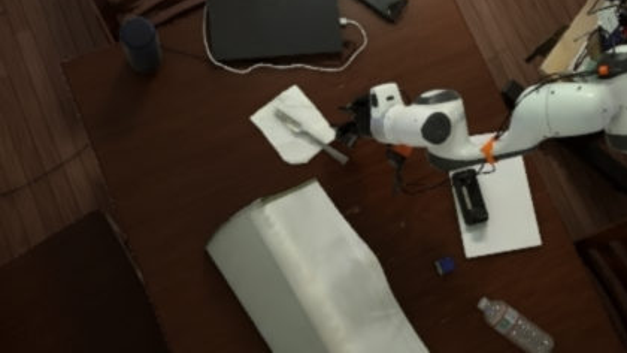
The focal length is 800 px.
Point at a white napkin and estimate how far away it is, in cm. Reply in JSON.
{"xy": [291, 103], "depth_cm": 200.0}
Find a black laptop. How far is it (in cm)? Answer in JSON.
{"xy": [247, 3], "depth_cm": 202.4}
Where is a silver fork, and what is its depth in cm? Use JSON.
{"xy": [297, 124], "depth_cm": 198.1}
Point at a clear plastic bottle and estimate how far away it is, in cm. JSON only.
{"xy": [502, 316], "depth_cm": 189.2}
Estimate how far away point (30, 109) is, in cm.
262.8
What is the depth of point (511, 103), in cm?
284.6
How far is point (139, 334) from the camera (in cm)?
209.5
